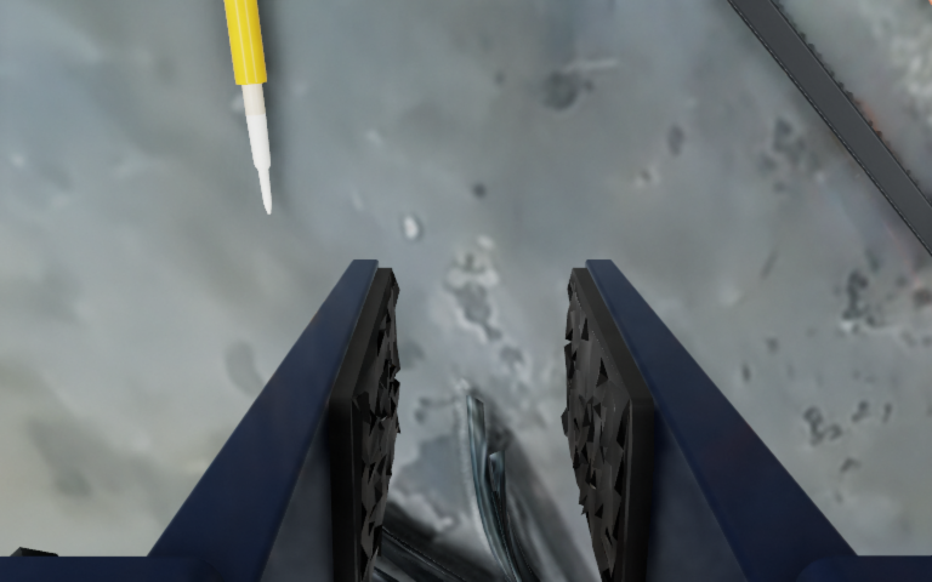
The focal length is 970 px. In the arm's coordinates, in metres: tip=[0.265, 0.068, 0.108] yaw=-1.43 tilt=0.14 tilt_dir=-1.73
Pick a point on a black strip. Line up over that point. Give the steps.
Black strip: at (845, 129)
Going straight down, the gripper lands at: (432, 231)
Error right in the image ≈ 0.088 m
Error up in the image ≈ 0.021 m
Image right, in the arm's axes = (cos(yaw), sin(yaw)) = (cos(-1.43), sin(-1.43)) = (0.140, -0.990)
Image up, in the arm's axes = (-sin(yaw), cos(yaw)) = (0.990, 0.140)
Move = error right × image right + error up × image up = 0.088 × (0.140, -0.990) + 0.021 × (0.990, 0.140) = (0.033, -0.084) m
New position = tip + move = (0.265, 0.068) + (0.033, -0.084) = (0.298, -0.016) m
Distance to move = √(0.033² + (-0.084)²) = 0.090 m
Lined up before the move (within 0.02 m)? 0.090 ≥ 0.02, so no
